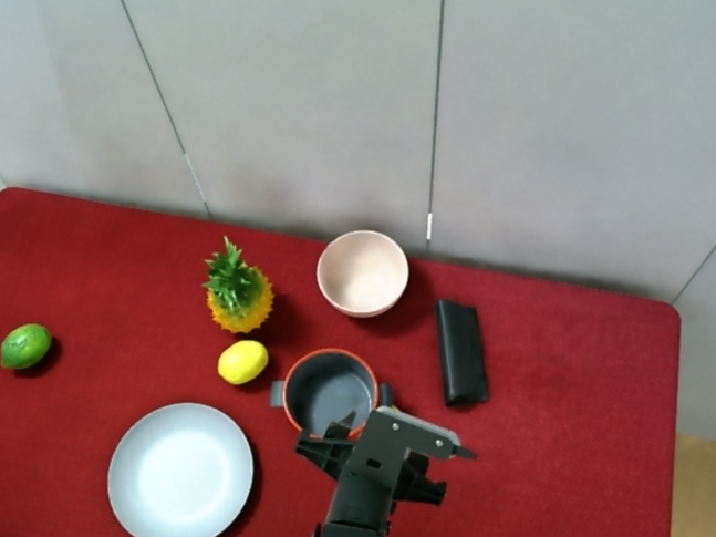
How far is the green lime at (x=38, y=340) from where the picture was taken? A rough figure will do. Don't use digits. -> One hundred thirty-two centimetres
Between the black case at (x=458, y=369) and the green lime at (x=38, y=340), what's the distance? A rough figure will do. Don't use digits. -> Sixty-seven centimetres
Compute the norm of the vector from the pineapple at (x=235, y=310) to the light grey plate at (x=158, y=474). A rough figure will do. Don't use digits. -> Twenty-eight centimetres
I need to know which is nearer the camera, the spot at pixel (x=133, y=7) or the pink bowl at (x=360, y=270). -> The spot at pixel (x=133, y=7)
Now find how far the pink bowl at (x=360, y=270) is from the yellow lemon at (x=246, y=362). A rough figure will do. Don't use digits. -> Twenty-six centimetres
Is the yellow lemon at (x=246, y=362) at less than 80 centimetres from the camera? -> No
